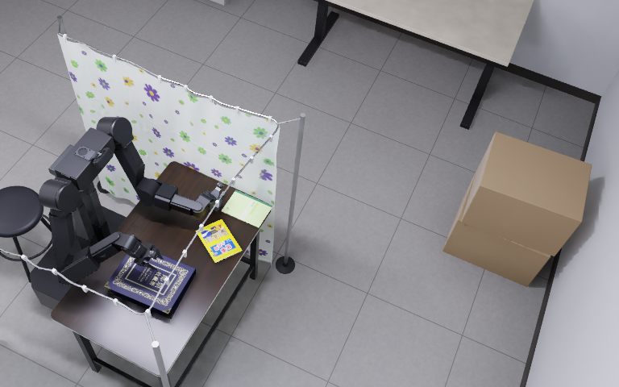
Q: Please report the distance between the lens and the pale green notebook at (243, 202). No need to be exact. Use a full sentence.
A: From where the picture was taken, the pale green notebook at (243, 202) is about 11 ft away.
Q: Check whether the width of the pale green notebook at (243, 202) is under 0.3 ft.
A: No
